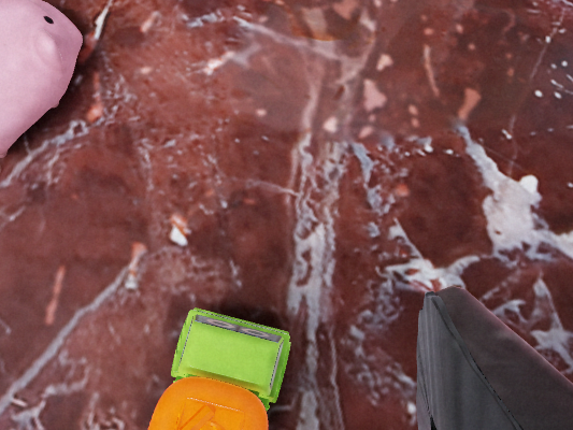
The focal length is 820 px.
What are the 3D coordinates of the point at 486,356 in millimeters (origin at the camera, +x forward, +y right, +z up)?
(68, 17, -12)

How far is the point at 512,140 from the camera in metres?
0.233

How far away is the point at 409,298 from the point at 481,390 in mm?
156

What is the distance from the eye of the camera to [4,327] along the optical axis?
0.676ft

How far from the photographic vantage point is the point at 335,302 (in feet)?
0.705

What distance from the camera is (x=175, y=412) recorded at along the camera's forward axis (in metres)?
0.168

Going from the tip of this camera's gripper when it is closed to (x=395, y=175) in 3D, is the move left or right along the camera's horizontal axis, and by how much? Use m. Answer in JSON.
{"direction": "right", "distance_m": 0.043}

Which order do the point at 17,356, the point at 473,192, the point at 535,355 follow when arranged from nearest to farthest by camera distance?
the point at 535,355 → the point at 17,356 → the point at 473,192

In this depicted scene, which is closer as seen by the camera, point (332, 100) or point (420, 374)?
point (420, 374)

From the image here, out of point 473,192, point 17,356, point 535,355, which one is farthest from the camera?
point 473,192

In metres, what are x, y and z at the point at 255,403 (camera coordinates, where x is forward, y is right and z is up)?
(0.172, -0.007, -0.040)

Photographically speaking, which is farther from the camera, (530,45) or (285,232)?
(530,45)

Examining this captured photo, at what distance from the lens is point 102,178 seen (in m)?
0.220

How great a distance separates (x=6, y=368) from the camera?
203 mm

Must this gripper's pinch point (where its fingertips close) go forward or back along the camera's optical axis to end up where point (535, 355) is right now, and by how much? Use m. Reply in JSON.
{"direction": "back", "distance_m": 0.024}

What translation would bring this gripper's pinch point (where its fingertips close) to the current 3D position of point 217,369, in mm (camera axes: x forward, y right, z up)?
(84, -2, -18)

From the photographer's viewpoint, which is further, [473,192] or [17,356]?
[473,192]

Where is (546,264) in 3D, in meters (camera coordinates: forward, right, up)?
(0.223, 0.071, -0.014)

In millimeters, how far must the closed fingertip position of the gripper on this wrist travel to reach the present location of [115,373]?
119

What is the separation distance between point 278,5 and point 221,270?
0.267 ft

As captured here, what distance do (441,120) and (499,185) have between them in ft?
0.081

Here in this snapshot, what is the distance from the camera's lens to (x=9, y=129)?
0.205 meters

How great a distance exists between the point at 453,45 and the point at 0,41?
0.126m

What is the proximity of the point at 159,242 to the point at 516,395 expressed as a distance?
164mm

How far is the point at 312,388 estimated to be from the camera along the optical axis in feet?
0.681

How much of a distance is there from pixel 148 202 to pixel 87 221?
0.017m

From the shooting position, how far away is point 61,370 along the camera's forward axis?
0.204 m
